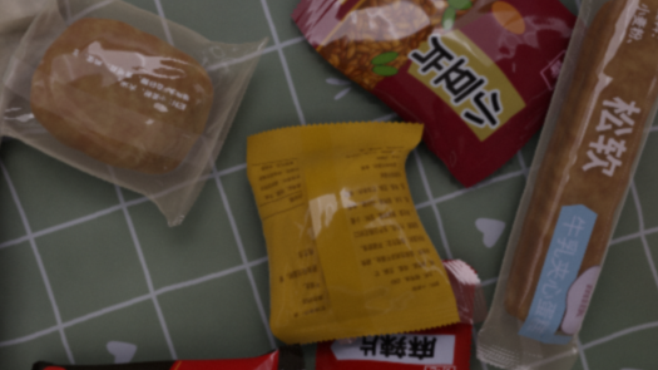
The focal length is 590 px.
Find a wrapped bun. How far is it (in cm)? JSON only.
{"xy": [152, 94], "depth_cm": 24.8}
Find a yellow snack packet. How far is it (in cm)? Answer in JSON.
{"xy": [335, 173], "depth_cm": 26.0}
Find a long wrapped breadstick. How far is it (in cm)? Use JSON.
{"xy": [549, 316], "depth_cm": 26.3}
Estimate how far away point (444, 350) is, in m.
0.29
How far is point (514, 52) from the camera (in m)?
0.28
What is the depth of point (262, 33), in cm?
29.0
